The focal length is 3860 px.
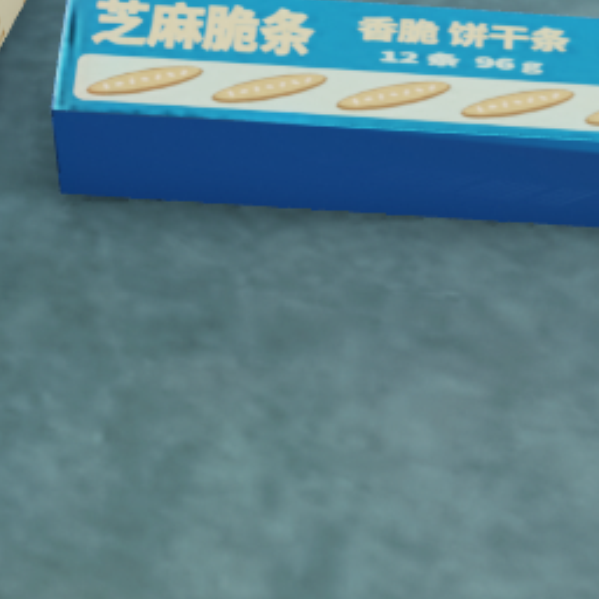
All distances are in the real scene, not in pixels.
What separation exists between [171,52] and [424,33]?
8.1 centimetres

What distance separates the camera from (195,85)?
4.023 feet

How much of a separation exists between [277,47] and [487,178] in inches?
3.13

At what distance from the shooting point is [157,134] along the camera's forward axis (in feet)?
4.028

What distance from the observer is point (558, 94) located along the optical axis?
1.220 meters

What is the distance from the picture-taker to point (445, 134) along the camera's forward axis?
1214 millimetres

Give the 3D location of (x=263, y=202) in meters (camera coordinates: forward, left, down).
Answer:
(1.253, 0.012, -0.032)

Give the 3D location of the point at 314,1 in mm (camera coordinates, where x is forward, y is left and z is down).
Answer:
(1246, -5, -96)

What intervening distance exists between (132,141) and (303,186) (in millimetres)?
57

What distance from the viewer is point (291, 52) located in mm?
1233

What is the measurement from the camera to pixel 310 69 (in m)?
1.229

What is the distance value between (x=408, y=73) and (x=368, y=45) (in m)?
0.017

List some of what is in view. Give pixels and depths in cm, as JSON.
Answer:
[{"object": "blue biscuit box", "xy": [476, 94], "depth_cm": 122.1}]

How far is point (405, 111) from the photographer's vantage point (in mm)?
1218

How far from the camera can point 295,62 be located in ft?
4.038
